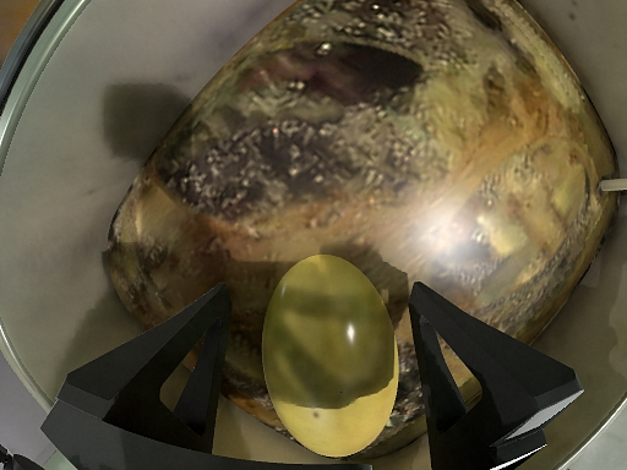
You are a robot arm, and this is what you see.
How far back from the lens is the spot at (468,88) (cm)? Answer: 10.1 cm
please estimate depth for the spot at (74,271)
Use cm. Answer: 9.9 cm
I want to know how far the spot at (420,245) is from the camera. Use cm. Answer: 11.4 cm
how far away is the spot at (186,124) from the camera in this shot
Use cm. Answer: 10.9 cm
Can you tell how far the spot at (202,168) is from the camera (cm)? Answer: 11.2 cm
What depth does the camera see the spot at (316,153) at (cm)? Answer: 10.9 cm
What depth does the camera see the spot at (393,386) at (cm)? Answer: 12.5 cm
